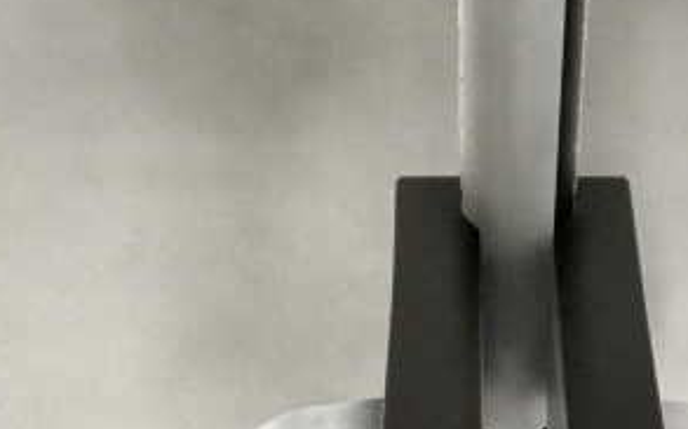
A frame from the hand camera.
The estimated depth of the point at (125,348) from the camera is 0.214m.
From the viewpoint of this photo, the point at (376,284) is 0.203m away.
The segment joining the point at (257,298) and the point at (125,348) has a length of 0.020m.
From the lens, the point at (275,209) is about 0.194m away.
